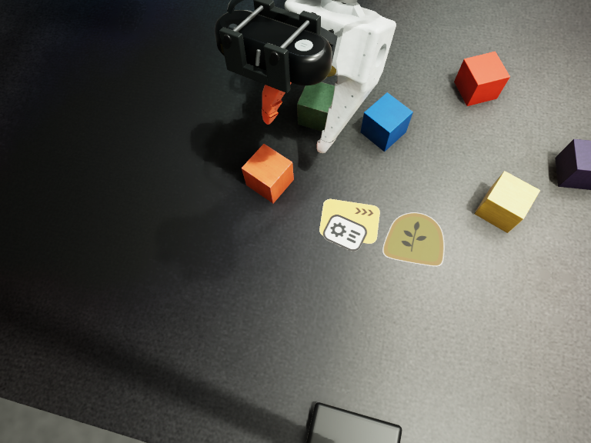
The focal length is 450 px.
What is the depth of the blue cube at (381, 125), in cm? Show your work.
Physical size ≈ 4.1 cm
Edge pixels: (370, 140), (400, 102)
Size in the image = √((400 − 370)² + (140 − 102)²) = 48 px
Distance from the camera = focal length × physical size / size in the image = 450 × 4.1 / 48 = 38.4 cm
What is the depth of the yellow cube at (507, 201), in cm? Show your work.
Physical size ≈ 4.1 cm
Edge pixels: (493, 225), (520, 179)
Size in the image = √((520 − 493)² + (225 − 179)²) = 53 px
Distance from the camera = focal length × physical size / size in the image = 450 × 4.1 / 53 = 34.8 cm
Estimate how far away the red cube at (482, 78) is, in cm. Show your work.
Physical size ≈ 4.5 cm
Edge pixels: (455, 85), (506, 72)
Size in the image = √((506 − 455)² + (85 − 72)²) = 53 px
Distance from the camera = focal length × physical size / size in the image = 450 × 4.5 / 53 = 38.2 cm
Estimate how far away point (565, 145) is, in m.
0.386
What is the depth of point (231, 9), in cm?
21.8
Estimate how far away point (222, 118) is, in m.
0.409
